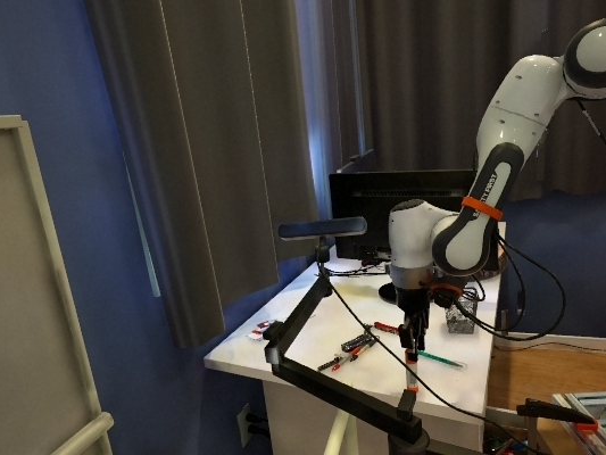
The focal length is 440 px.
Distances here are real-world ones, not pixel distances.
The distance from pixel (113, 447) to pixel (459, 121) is 78 inches.
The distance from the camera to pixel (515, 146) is 32 inches.
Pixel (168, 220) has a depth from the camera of 39 inches.
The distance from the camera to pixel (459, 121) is 87 inches.
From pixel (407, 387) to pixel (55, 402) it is 29 inches.
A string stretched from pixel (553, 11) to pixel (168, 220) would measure 77 inches.
